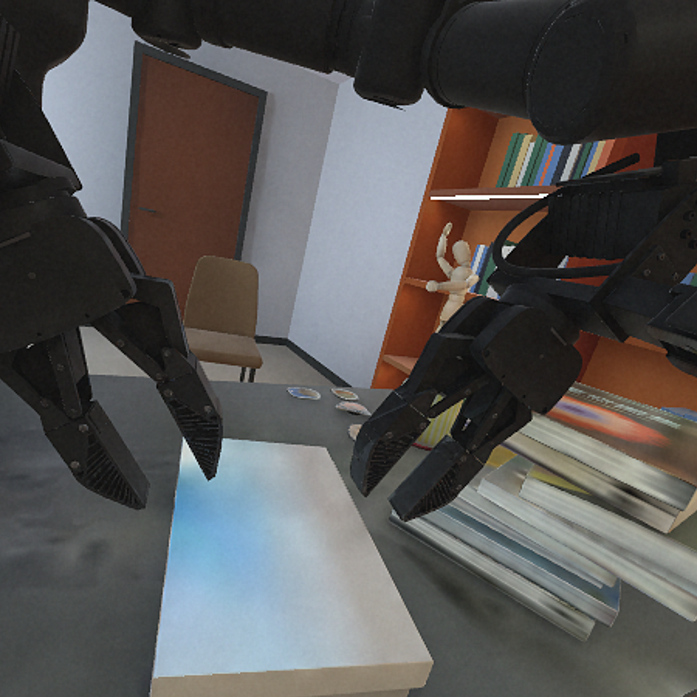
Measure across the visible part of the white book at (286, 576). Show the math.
True size ≈ 14.7 cm
Edge pixels: (166, 573), (391, 580)
Size in pixels = √((391 - 166)² + (580 - 573)²) = 225 px
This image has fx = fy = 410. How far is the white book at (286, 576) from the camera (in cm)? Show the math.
Depth = focal length · true size / size in pixels = 410 · 14.7 / 225 = 26.8 cm
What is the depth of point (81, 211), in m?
0.205
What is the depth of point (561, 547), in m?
0.340
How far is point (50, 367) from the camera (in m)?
0.226
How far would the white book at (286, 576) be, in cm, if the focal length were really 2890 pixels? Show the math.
Depth = focal length · true size / size in pixels = 2890 · 14.7 / 225 = 188.8 cm
